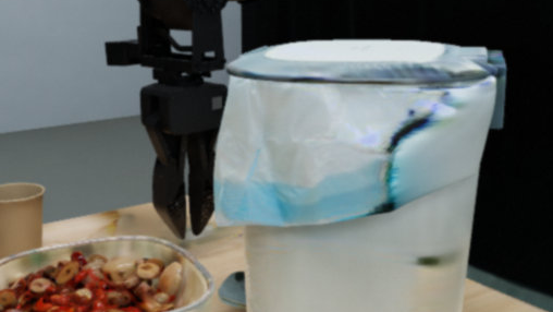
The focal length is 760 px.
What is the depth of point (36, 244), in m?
0.87
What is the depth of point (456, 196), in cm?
58.9
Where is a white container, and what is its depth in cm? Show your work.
Location: (348, 150)
Edges: (216, 151), (483, 151)
Span in pixels = 483 - 216 = 267 px
Physical span ≈ 20.5 cm
Depth = focal length · physical span / span in pixels = 760 · 20.5 / 267 = 58.4 cm
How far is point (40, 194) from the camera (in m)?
0.86
